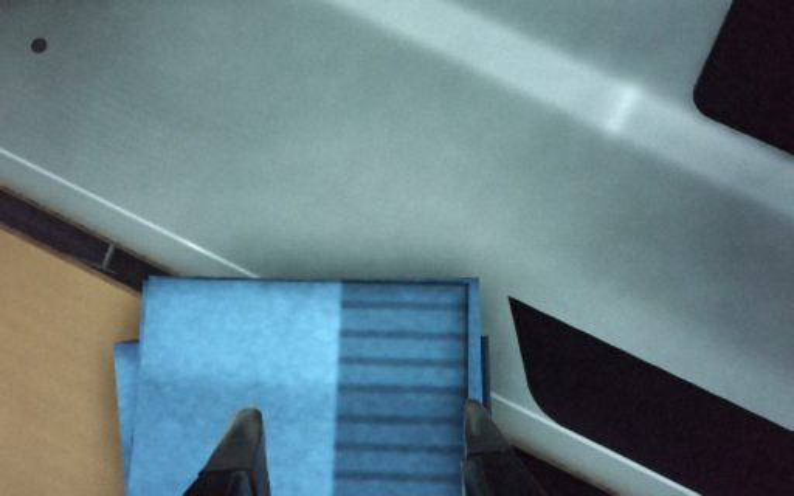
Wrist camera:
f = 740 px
Q1. How far does the TCP still need to travel forward to reach the level of the spot at 785,468?
A1. 5.9 cm

Q2. Which way is the spot at 168,233, left or right of the gripper jaws?
A2. left

Q3. Left or right: where is the spot at 785,468 relative to the jaws?
A3. right

Q4. What is the Euclidean distance from the gripper fingertips to the spot at 343,70?
A4. 14.7 cm

